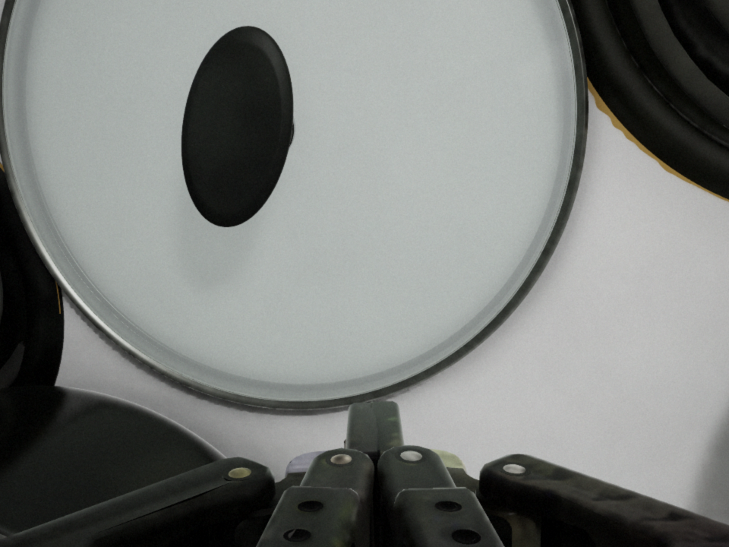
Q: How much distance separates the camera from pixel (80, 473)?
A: 254 mm.
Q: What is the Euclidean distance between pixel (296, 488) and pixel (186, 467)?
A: 180 mm.
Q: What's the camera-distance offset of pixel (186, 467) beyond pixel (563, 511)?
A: 160 mm.
